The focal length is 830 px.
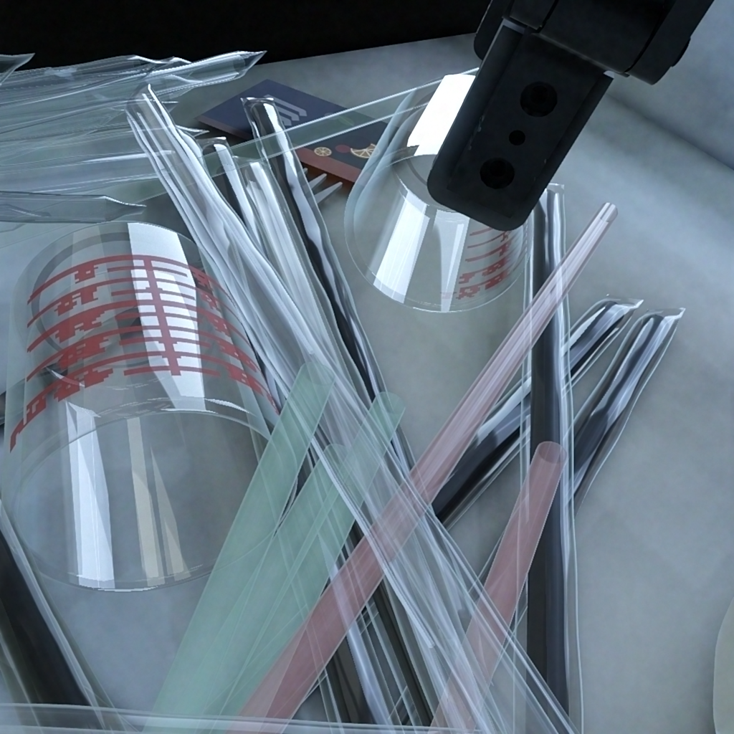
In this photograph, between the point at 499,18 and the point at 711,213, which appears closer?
the point at 499,18

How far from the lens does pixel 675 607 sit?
0.154 m

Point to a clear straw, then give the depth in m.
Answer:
(358, 444), 0.129 m

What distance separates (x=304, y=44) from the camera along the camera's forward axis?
0.304m

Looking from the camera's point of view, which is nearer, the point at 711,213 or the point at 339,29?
the point at 711,213

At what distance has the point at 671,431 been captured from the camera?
18.8 centimetres

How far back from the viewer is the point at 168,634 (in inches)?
5.34

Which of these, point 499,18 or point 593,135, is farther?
point 593,135

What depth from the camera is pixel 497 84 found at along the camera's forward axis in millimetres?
151

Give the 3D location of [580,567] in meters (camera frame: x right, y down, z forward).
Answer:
(0.041, 0.038, 0.157)

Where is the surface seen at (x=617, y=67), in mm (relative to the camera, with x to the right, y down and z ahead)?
(37, -45, 123)

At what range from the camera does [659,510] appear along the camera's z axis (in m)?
0.171

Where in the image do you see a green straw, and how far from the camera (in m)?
(237, 587), 0.105 m

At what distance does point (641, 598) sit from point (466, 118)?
3.79 inches

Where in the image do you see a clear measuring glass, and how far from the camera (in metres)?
(115,403), 0.112 metres

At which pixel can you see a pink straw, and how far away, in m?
(512,568), 0.131 m

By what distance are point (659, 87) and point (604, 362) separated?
156 mm

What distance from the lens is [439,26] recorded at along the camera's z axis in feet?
1.107

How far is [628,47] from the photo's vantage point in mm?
119

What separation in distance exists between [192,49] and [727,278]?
0.187 m

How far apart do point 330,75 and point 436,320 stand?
13.6 cm
